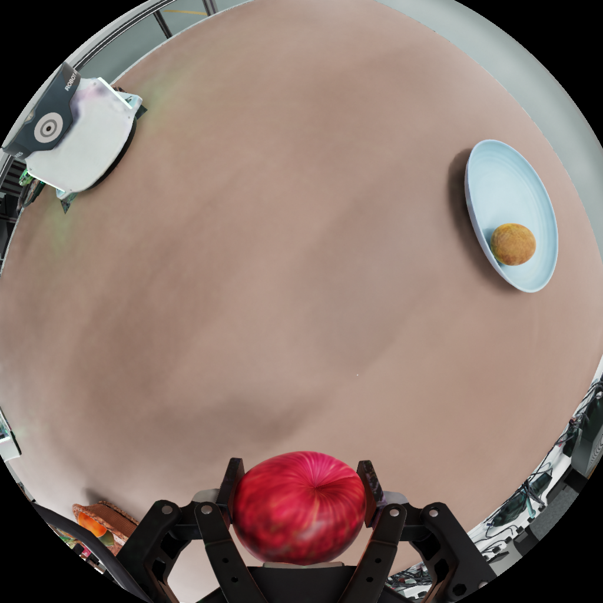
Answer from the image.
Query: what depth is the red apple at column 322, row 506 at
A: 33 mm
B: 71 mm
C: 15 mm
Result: B
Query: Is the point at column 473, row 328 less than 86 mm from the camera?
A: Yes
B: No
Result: B
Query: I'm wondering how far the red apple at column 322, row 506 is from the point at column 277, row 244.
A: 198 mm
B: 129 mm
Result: A
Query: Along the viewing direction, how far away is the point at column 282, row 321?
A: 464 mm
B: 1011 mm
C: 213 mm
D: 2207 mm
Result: C
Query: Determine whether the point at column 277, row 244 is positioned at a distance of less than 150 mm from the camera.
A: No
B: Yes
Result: A
